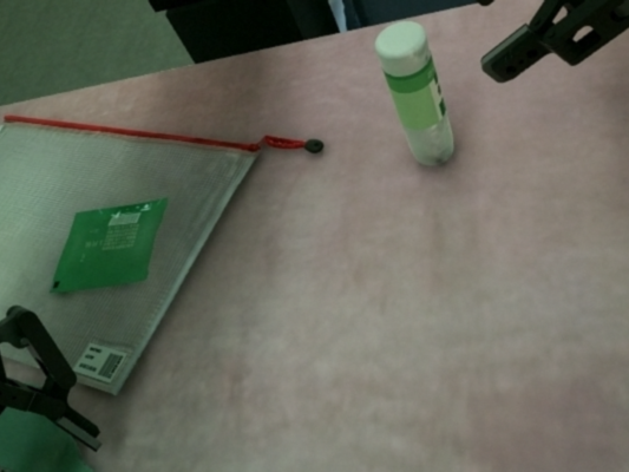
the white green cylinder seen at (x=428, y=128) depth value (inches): 21.1
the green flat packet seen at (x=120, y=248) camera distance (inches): 24.5
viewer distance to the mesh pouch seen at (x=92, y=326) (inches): 23.3
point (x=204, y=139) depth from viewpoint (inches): 26.5
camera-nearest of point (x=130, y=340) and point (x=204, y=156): point (x=130, y=340)
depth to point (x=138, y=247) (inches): 24.4
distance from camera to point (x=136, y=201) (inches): 26.1
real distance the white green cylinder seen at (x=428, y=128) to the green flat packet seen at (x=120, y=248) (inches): 10.8
